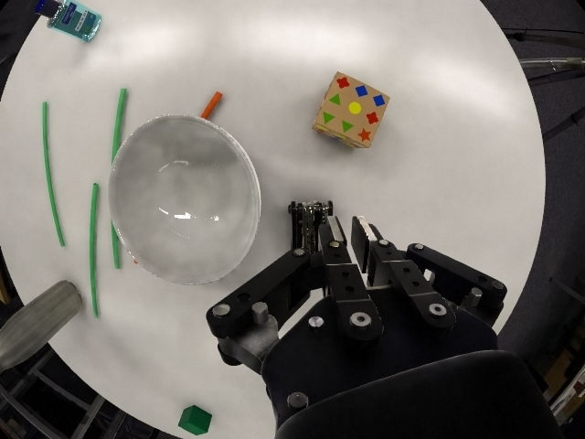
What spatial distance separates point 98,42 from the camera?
0.211 meters

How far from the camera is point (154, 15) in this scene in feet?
0.681

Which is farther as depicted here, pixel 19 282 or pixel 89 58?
pixel 19 282

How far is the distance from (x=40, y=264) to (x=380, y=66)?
673 millimetres

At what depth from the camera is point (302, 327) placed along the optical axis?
3.02 inches

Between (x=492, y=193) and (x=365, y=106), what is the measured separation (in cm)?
23.7

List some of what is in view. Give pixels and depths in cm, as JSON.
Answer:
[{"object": "green straw", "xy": [121, 101], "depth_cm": 23.3}, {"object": "metal bottle", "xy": [64, 303], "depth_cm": 27.3}, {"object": "patterned cube", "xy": [348, 115], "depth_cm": 19.8}, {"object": "green cube", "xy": [199, 423], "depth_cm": 35.8}, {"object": "blue sanitizer bottle", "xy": [87, 29], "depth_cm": 18.6}]

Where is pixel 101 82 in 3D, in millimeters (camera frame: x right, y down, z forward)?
(-261, -187, 230)

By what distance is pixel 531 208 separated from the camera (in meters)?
0.271

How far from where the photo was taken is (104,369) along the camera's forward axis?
381 millimetres

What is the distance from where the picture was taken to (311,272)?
115 mm

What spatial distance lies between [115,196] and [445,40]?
1.380ft

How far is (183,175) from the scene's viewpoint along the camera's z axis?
260 millimetres

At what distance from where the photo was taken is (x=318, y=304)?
8.7 centimetres

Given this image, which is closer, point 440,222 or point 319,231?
point 319,231

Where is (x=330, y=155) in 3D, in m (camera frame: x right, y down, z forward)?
(0.041, -0.069, 0.260)

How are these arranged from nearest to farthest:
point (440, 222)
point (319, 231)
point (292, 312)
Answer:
1. point (292, 312)
2. point (319, 231)
3. point (440, 222)

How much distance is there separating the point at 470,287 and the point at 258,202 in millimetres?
154
